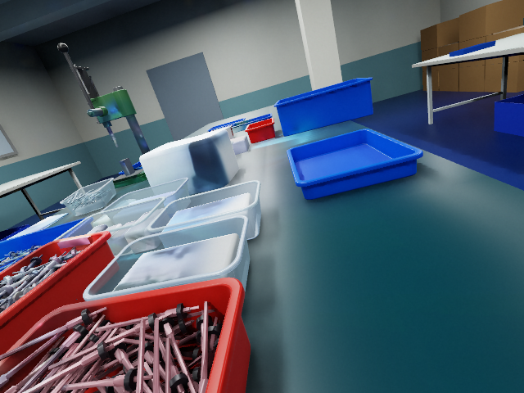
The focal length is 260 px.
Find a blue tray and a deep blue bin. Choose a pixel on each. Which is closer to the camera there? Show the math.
Blue tray: pixel (360, 154), depth ≈ 65.7 cm
Deep blue bin: pixel (299, 110), depth ≈ 110.5 cm
Comparison: 65.7 < 110.5
Closer: blue tray
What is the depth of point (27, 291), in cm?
34.4
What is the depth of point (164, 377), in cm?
20.3
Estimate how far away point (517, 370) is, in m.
0.17
